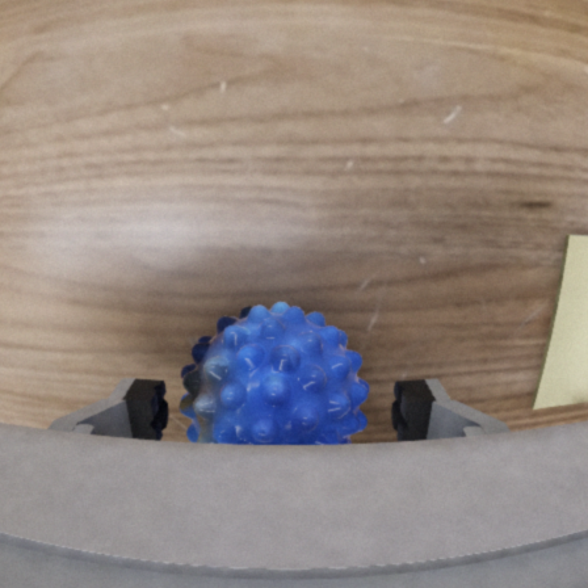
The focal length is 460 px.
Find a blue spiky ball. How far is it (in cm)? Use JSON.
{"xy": [274, 365], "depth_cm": 12.4}
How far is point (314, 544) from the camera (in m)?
0.070
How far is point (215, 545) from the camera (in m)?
0.070
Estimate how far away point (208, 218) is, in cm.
16.5
